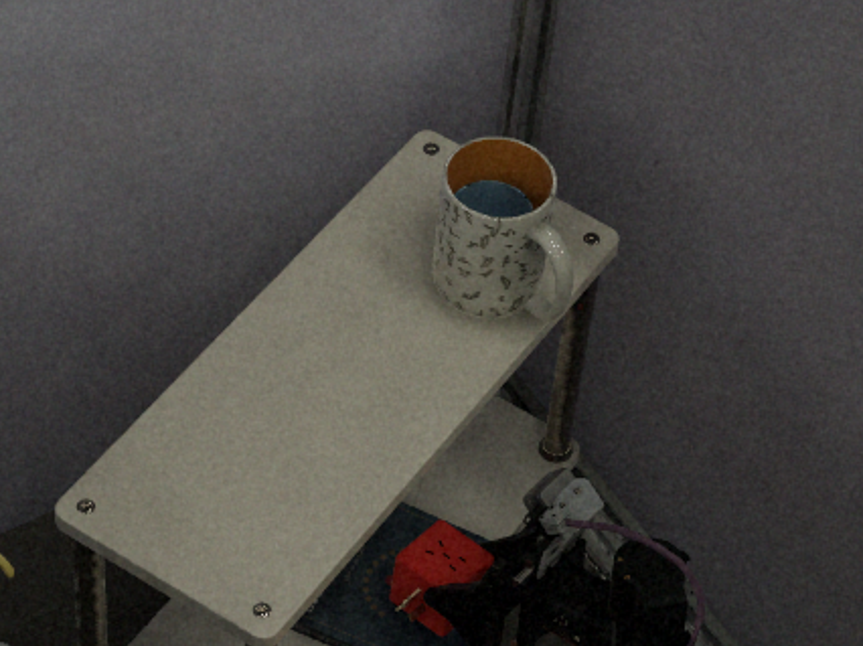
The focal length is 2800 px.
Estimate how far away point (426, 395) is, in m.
2.18
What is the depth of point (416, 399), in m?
2.18
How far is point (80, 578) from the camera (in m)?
2.15
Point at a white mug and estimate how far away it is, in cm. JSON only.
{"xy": [468, 258], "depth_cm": 217.7}
